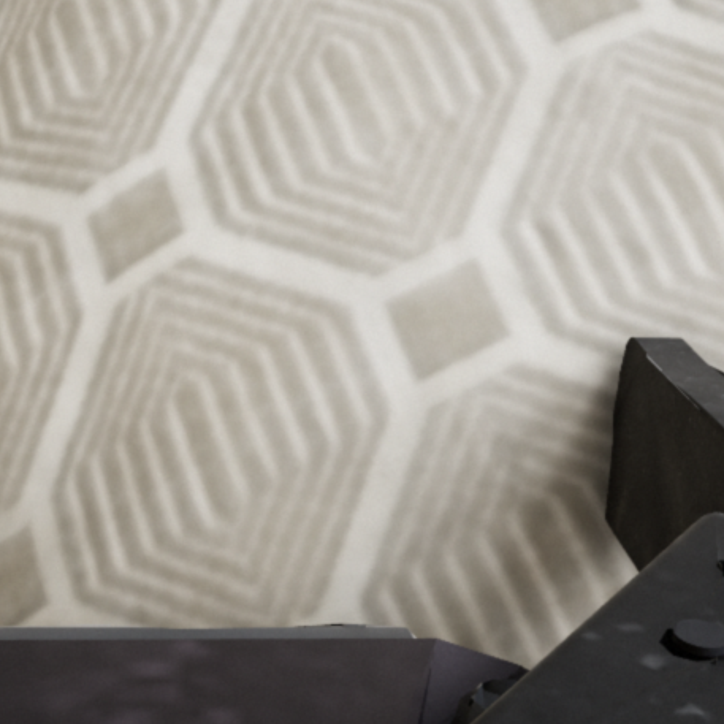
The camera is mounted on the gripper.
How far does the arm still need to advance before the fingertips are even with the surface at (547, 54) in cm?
0.9
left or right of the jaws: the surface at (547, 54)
right
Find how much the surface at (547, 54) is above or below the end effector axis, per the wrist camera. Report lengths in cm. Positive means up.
+4.2
